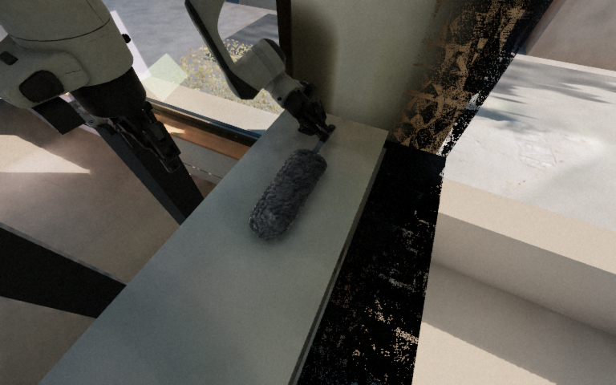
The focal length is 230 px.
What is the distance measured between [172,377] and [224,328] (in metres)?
0.109

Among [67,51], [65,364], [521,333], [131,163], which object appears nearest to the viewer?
[67,51]

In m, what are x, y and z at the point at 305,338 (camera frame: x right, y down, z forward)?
(-0.005, 0.284, 0.456)

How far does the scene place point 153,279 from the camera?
1.700 feet

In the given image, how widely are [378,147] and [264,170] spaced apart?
0.384 m

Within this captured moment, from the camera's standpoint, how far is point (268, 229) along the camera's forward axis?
0.530 m

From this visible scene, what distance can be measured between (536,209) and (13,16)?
6.050 ft

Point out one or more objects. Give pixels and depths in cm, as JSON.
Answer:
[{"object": "grey duster", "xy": [280, 210], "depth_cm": 55.0}]

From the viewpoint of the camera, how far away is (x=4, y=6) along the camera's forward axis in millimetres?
193

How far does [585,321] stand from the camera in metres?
1.381

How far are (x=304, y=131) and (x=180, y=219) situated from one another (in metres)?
0.889

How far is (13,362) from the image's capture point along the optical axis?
44.41 inches

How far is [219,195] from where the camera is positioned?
2.158ft

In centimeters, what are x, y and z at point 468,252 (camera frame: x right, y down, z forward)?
(94.6, 35.3, 138.0)

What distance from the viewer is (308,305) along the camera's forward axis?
0.491m

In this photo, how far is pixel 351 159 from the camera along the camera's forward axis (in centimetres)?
75.0

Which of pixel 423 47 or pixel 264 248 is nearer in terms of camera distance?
pixel 264 248

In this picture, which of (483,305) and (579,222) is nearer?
(579,222)
